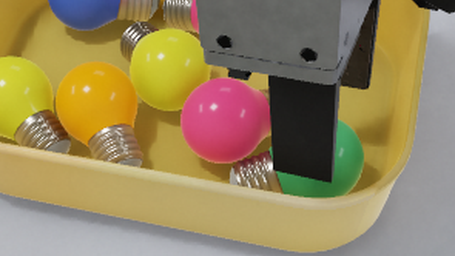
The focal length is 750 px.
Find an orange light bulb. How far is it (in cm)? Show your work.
Pixel: (94, 121)
Opposite edges: (60, 120), (136, 112)
Size in the image = sqrt((136 - 60)^2 + (120 - 112)^2) = 76 px
Physical size: about 4.0 cm
Distance from the camera = focal length * physical size / size in the image = 750 * 4.0 / 76 = 39.5 cm
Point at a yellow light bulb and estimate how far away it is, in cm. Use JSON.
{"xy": [25, 114], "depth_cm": 38.8}
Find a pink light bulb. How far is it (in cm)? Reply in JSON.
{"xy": [225, 138], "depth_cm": 36.5}
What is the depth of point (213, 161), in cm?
38.1
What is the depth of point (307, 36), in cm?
21.7
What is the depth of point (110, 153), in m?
0.377
